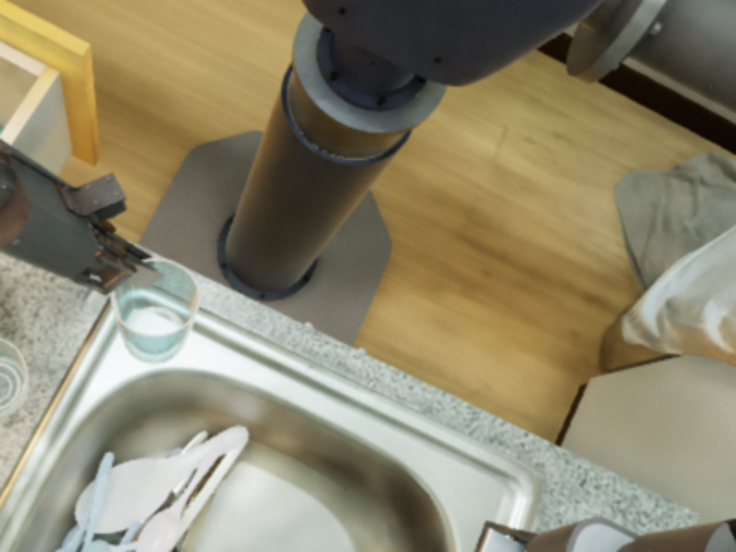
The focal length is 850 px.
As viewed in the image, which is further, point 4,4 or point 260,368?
point 4,4

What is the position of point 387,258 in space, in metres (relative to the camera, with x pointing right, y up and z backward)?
(0.041, 0.038, -1.843)

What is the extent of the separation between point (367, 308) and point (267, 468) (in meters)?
0.803

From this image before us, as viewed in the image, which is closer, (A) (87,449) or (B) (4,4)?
(A) (87,449)

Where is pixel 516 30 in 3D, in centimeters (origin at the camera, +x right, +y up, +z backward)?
(12.1, 20.2, -69.1)

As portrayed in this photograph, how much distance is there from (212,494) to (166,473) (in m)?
0.064

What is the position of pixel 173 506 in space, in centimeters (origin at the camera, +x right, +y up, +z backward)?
(-21.7, -25.7, -95.2)

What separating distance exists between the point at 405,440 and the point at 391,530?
16.4cm

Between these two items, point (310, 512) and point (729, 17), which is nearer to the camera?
point (729, 17)

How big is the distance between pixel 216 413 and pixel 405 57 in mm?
471

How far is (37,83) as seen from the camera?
1.021 metres

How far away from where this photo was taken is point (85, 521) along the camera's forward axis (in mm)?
932

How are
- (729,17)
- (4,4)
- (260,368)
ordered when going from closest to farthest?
(729,17) < (260,368) < (4,4)

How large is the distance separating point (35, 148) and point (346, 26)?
1.724 ft

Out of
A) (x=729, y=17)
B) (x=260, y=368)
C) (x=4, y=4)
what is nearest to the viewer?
(x=729, y=17)

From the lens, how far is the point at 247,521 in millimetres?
1011

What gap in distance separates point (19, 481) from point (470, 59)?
57.5 centimetres

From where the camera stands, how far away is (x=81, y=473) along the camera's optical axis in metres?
0.933

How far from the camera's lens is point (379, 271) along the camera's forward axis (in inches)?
72.12

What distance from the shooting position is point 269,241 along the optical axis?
4.684ft

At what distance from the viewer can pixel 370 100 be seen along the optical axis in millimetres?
946

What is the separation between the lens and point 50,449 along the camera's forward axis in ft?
2.686

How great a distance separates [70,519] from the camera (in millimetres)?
943
